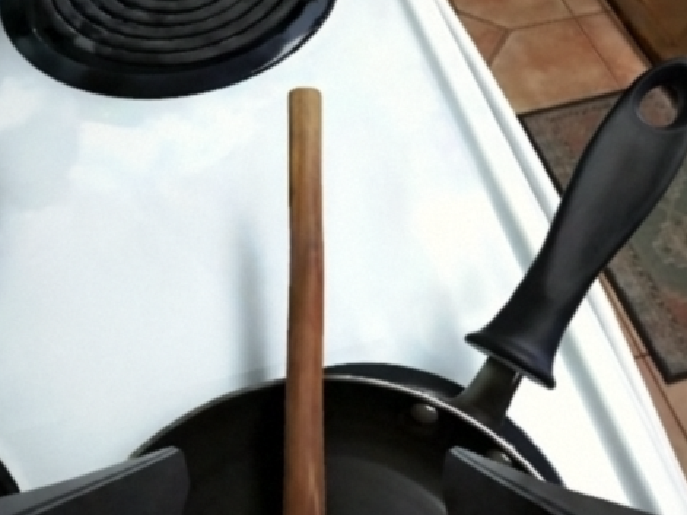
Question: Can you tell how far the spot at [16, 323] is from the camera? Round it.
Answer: Approx. 0.26 meters

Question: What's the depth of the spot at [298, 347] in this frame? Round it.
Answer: Approx. 0.19 meters

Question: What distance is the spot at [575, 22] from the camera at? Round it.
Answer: Approx. 1.67 meters

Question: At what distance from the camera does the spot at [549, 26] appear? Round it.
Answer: Approx. 1.66 meters

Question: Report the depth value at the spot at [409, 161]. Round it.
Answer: Approx. 0.31 meters

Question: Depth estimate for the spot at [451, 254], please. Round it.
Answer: Approx. 0.28 meters

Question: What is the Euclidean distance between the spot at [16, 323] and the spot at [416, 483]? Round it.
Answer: Approx. 0.21 meters

